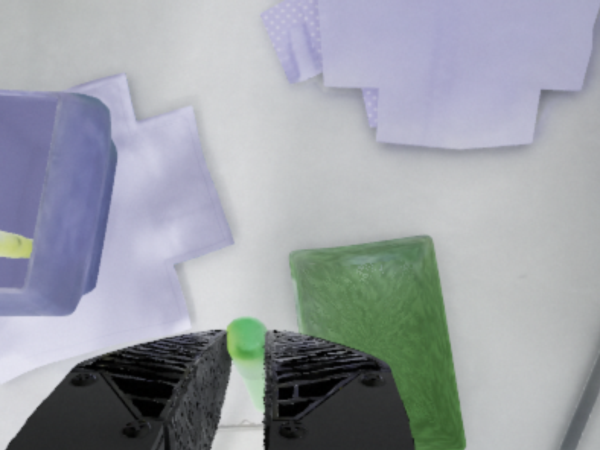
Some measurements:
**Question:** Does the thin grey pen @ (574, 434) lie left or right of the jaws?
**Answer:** right

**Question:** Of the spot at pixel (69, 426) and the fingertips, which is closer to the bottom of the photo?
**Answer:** the spot at pixel (69, 426)

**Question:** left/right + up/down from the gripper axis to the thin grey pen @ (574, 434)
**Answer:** 198mm right, 126mm down

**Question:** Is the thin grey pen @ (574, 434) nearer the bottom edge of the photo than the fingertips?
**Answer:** yes

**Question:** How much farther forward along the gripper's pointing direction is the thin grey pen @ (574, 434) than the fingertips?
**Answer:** about 160mm

